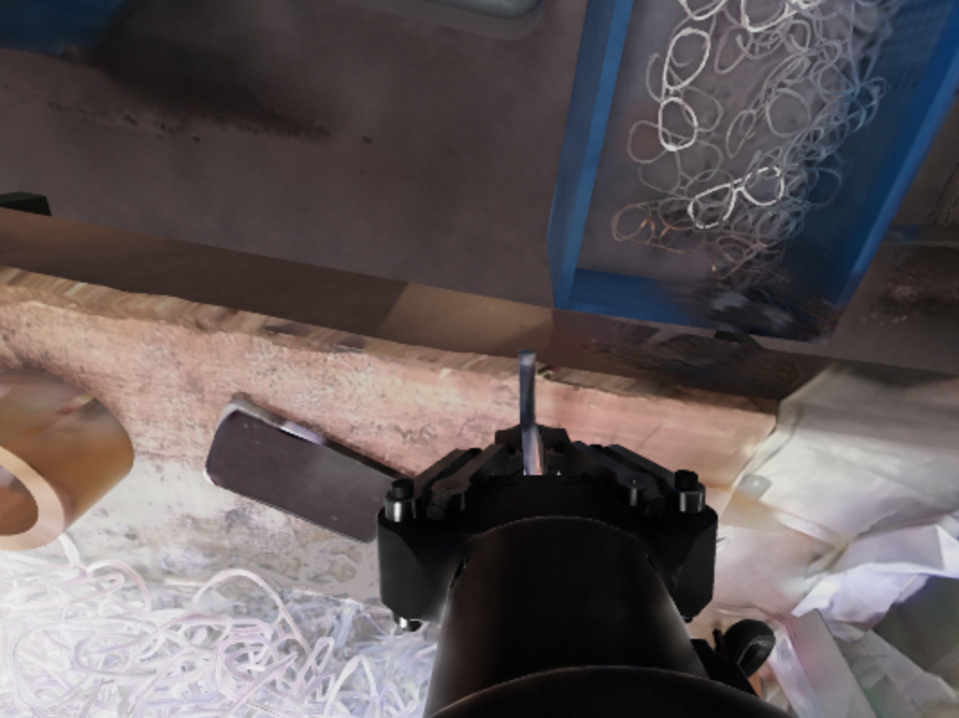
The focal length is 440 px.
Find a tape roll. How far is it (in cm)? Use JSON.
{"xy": [51, 434], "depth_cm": 25.5}
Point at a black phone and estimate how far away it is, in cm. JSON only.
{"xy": [348, 504], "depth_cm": 31.4}
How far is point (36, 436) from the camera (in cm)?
24.9
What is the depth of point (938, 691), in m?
0.357
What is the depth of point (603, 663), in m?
0.055
